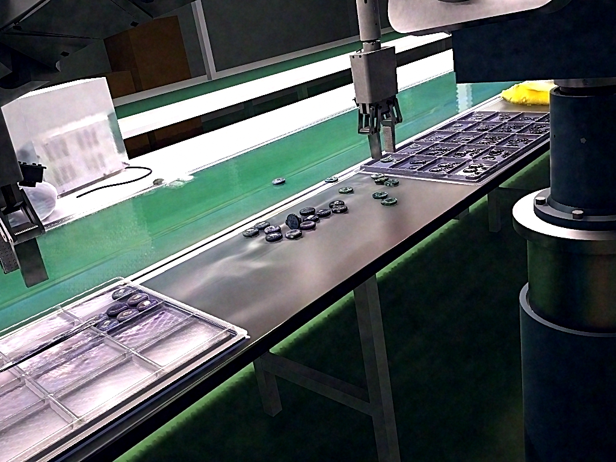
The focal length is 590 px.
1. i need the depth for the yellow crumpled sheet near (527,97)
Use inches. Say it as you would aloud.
Sixty-two inches.
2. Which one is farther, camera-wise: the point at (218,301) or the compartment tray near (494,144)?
The compartment tray near (494,144).
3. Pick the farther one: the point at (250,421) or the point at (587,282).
The point at (250,421).
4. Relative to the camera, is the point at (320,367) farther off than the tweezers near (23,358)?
Yes.
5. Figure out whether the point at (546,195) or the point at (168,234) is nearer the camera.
The point at (546,195).
